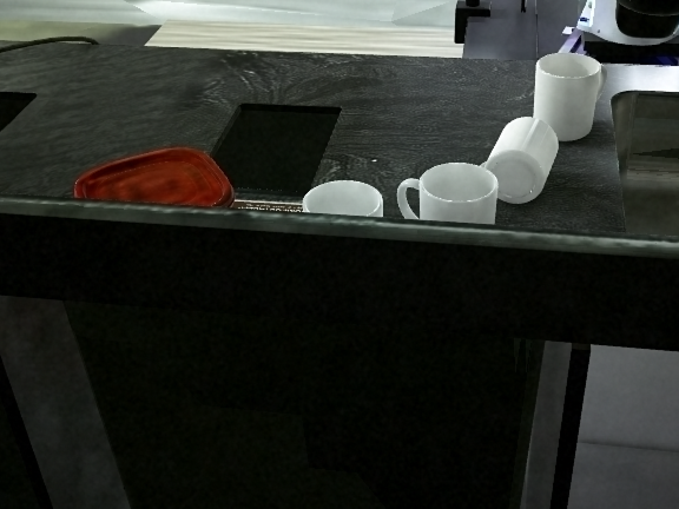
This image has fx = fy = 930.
is the surface at (65,494) nearer to camera compared to the surface at (122,246)
(Y/N)
N.
Estimate the camera's range to the white mug at pixel (520,157). Answer in centimetres. No need to be exact.
101 cm.
I want to know how far the surface at (333,304) is from the white mug at pixel (520,157). Answer in centimetres. No need to be exact.
Approximately 29 cm.
Depth of the surface at (151,211) from the viewer? Answer in centimetres. No need to be exact.
Looks like 88 cm.
Is the surface at (333,304) more in the foreground than the surface at (368,123)? (Y/N)
Y.
In this picture, how far from the camera is the surface at (677,78)? Answer in centimetres. No need to be exact.
It's roughly 130 cm from the lens.
Can you tell how far the surface at (562,394) is from the camera? Answer in centimetres. No need to be exact.
Roughly 94 cm from the viewpoint.
